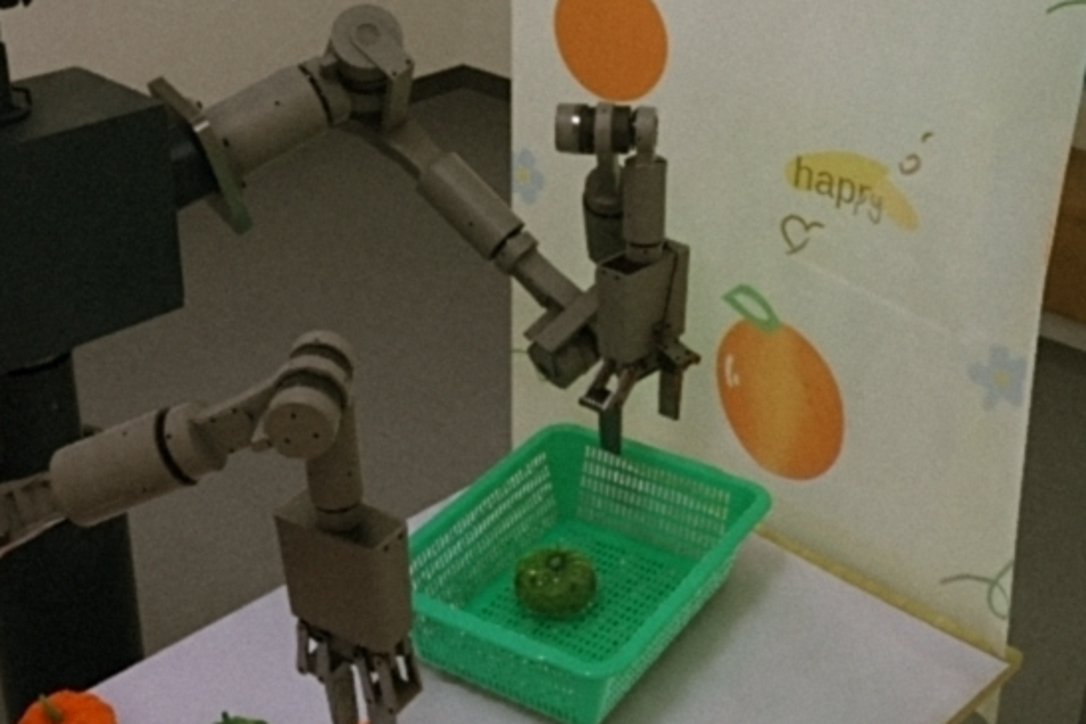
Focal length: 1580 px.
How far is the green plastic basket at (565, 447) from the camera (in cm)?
161.2
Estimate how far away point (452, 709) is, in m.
1.440
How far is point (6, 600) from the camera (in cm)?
160.2
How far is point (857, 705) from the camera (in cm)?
144.6
